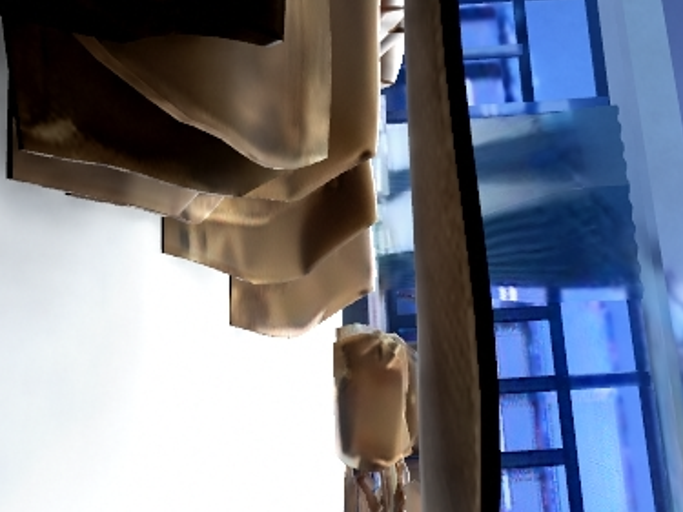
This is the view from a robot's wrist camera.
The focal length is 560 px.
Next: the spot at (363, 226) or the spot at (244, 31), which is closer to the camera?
spot at (244, 31)
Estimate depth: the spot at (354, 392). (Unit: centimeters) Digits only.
184.8
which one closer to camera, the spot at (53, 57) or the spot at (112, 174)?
spot at (53, 57)
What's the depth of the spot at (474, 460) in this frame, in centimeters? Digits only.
15.0
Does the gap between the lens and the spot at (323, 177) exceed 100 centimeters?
no
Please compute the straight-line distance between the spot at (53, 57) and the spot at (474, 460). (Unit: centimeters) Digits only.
26.4
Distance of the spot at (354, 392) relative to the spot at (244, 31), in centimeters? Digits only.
163.4
